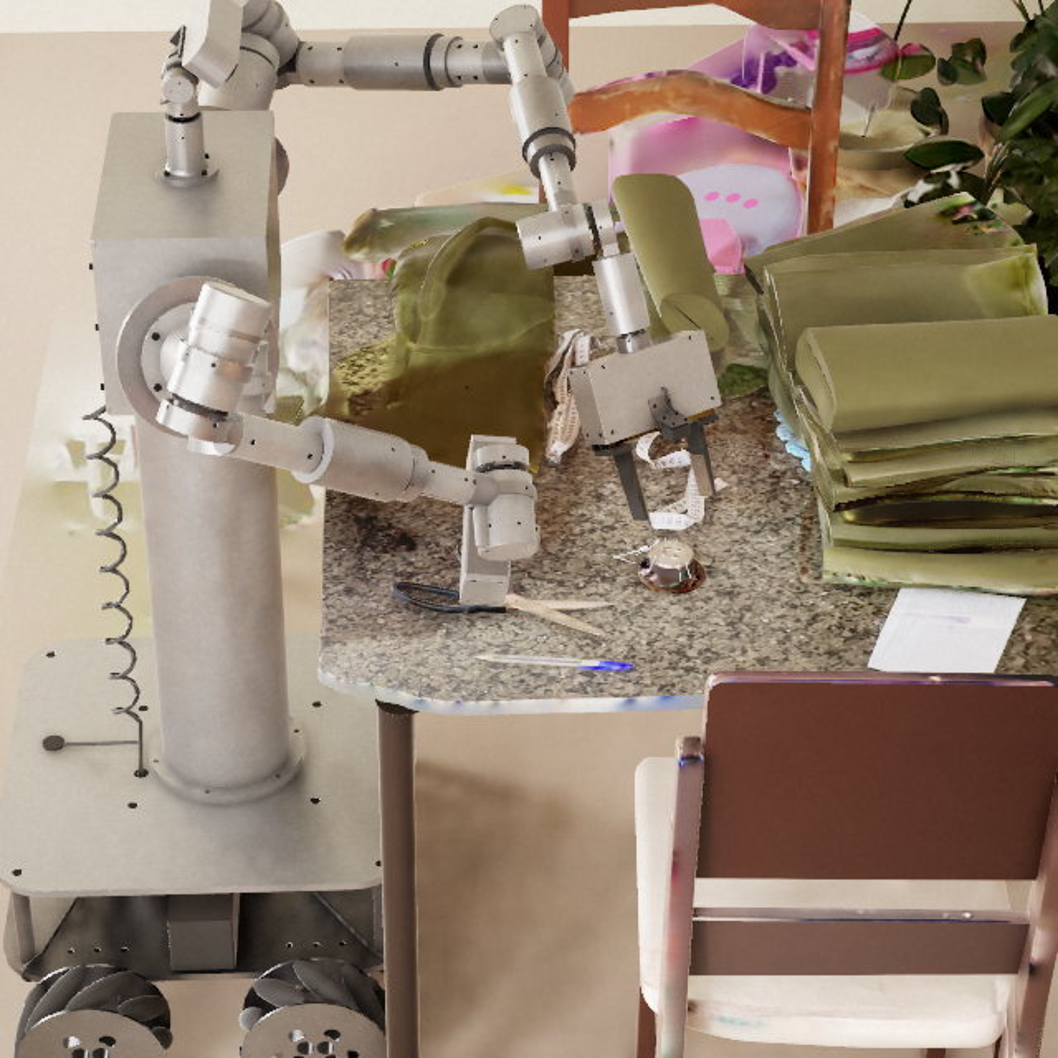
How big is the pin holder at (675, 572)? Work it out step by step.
Actual size: about 7.0 cm
Opposite edges: (638, 566), (702, 566)
Size in the image = 702 - 638 = 64 px
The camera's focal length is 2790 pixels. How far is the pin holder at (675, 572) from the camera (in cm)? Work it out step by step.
Depth = focal length * actual size / size in the image = 2790 * 7.0 / 64 = 305.2 cm
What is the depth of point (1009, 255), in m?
3.280
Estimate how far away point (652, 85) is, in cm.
403.0
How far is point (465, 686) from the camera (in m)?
2.841
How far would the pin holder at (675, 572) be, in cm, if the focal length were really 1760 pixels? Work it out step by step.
Depth = focal length * actual size / size in the image = 1760 * 7.0 / 64 = 192.5 cm
